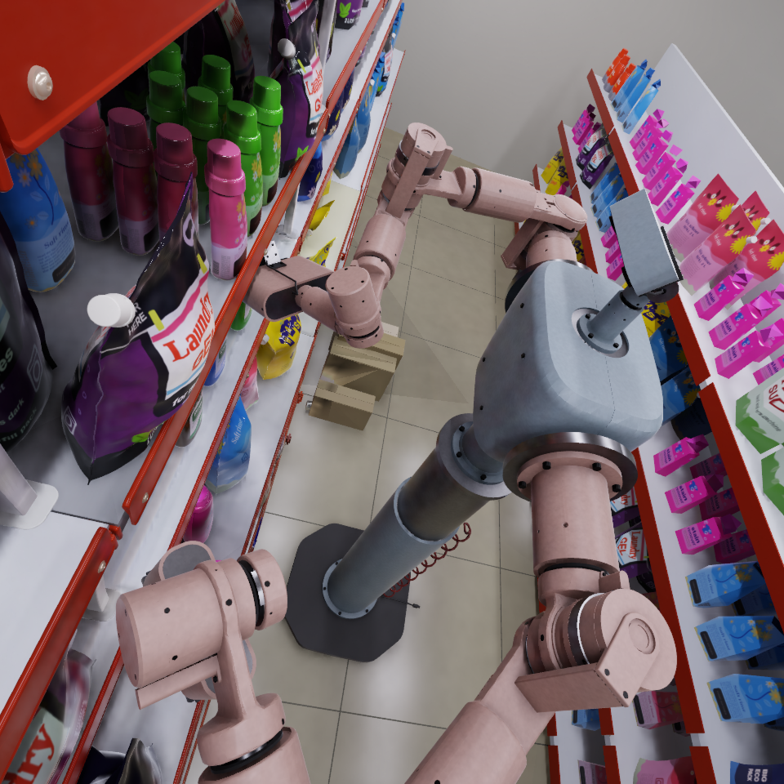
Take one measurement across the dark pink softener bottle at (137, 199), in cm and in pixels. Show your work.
Actual size ≈ 16.0 cm
Opposite edges: (125, 107), (145, 254)
Size in the image = √((145 - 125)² + (254 - 107)²) = 148 px
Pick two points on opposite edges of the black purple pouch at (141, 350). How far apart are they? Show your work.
Actual size ≈ 27.3 cm
Opposite edges: (106, 474), (192, 172)
Size in the image = √((192 - 106)² + (474 - 172)²) = 314 px
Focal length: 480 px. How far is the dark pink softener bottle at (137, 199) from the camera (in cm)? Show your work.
Depth = focal length · actual size / size in the image = 480 · 16.0 / 148 = 51.9 cm
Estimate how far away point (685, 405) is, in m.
1.586
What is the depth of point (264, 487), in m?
1.134
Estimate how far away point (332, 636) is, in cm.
162.9
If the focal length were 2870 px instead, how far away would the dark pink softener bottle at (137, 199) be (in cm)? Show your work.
Depth = focal length · actual size / size in the image = 2870 · 16.0 / 148 = 310.3 cm
